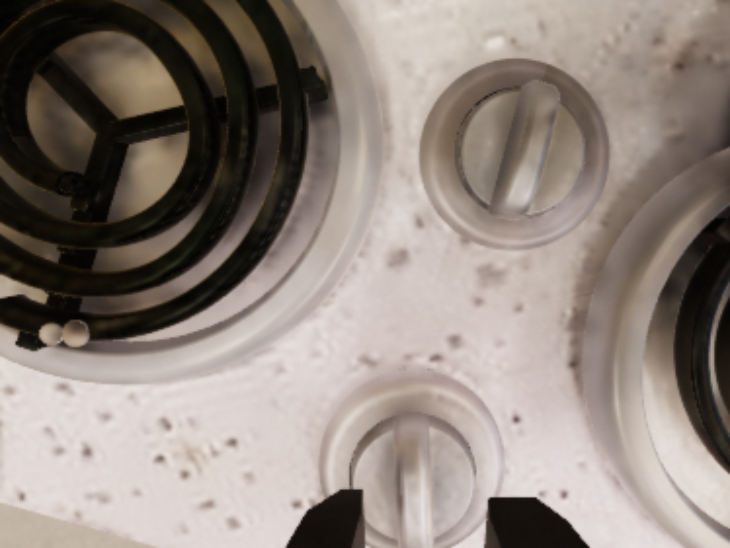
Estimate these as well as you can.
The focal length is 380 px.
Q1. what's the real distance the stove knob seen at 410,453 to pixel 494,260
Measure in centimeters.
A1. Looks like 5.6 cm.

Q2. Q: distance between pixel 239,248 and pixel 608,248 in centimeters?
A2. It comes to 10.1 cm.

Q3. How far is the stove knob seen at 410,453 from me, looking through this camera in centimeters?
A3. I'd estimate 9.9 cm.

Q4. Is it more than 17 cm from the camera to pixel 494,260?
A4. No

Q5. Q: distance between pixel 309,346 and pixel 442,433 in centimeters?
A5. That's roughly 4.4 cm.

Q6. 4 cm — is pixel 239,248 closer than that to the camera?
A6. No

